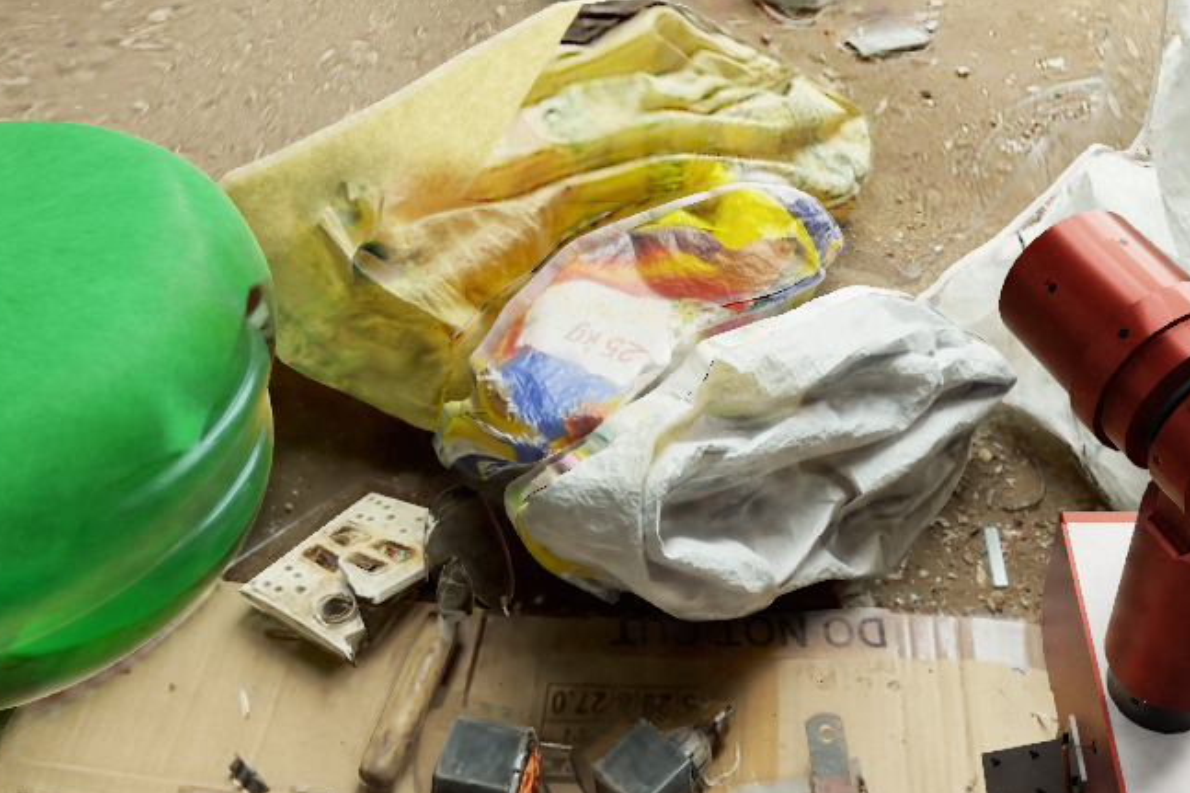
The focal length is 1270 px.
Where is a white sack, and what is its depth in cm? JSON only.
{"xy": [845, 383], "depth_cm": 88.2}
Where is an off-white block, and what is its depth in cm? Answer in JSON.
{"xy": [337, 606], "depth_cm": 92.5}
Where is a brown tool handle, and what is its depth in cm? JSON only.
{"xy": [377, 753], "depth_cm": 84.7}
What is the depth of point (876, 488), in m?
0.91
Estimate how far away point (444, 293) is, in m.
1.01
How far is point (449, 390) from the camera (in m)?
1.05
